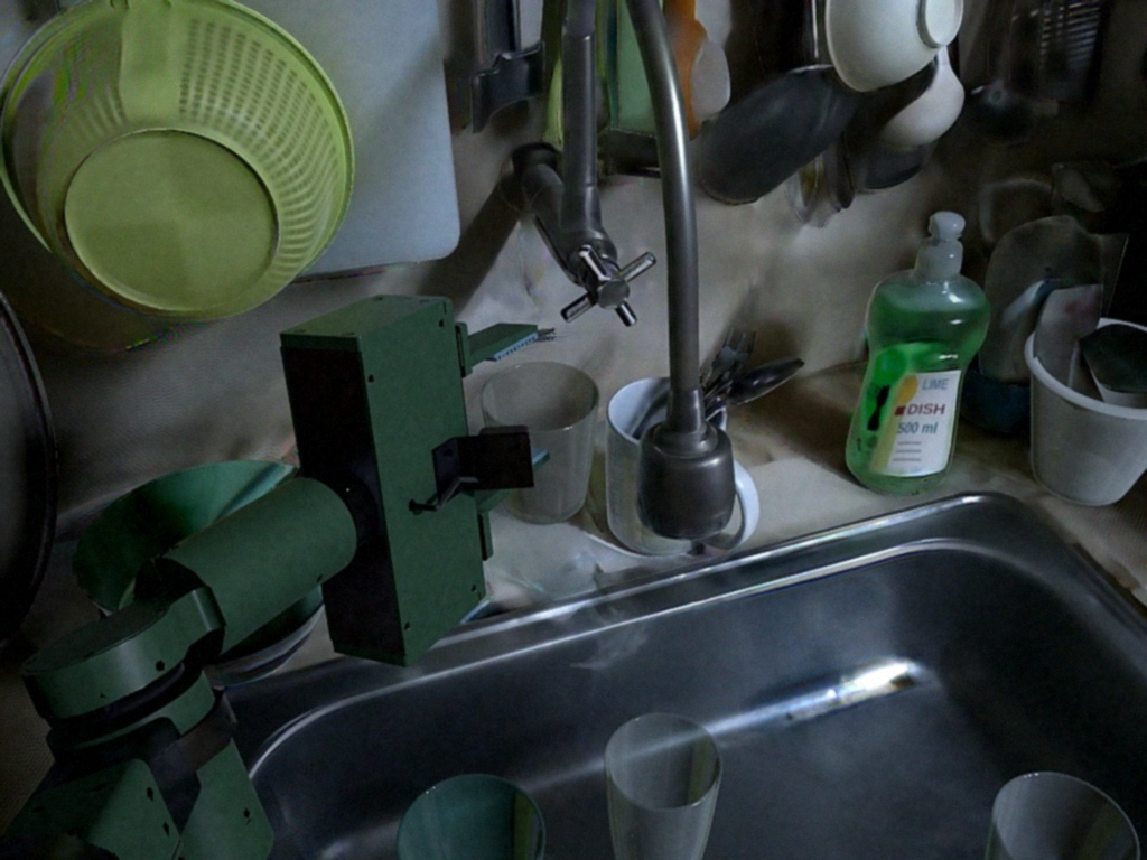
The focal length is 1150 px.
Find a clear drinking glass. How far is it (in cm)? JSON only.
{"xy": [673, 805], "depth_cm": 75.1}
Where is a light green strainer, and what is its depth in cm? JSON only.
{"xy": [193, 138], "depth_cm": 56.2}
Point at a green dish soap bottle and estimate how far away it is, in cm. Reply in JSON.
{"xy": [913, 371], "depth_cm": 78.5}
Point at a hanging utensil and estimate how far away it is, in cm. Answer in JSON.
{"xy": [753, 152], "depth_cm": 77.2}
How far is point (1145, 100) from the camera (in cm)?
92.7
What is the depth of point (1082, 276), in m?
0.857
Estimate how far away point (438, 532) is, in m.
0.528
